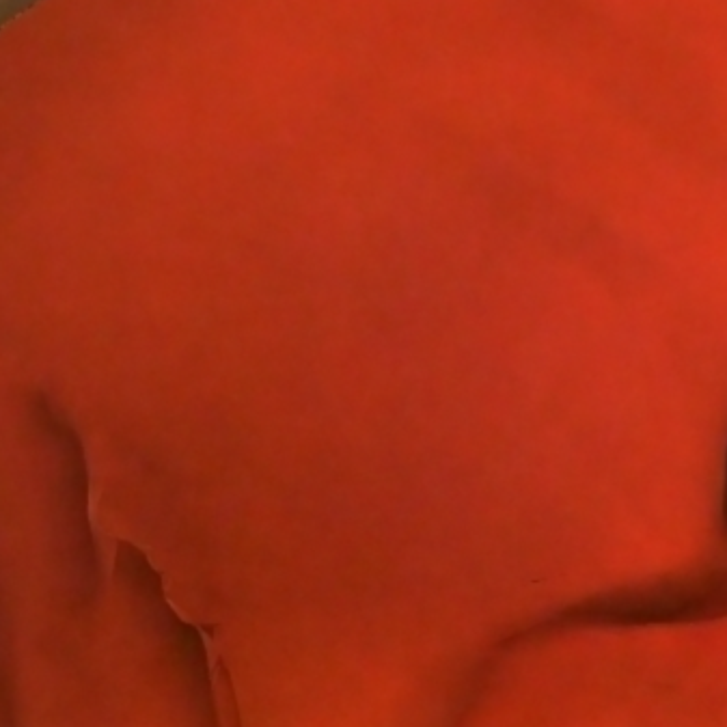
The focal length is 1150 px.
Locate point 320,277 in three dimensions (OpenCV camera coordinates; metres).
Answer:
(-0.006, -0.011, 0.158)

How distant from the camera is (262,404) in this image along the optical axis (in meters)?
0.157

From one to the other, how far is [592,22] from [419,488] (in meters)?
0.069

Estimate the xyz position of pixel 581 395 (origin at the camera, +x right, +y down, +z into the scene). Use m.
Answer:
(0.030, 0.004, 0.157)

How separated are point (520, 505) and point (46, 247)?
7.2 cm

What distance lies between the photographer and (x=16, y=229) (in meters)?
0.162

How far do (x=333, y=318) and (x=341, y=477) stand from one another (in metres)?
0.022

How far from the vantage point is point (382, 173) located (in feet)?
0.520

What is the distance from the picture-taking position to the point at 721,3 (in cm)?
16.1

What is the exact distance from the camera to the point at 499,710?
0.149 meters

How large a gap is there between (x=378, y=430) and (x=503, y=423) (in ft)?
0.056

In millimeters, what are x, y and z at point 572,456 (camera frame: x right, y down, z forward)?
(29, 13, 156)

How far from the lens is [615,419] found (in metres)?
0.158

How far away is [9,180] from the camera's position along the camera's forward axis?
0.162 meters

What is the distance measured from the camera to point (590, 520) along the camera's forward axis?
0.155 meters

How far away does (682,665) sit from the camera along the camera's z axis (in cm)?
13.7

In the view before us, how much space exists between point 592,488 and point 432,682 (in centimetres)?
3.4
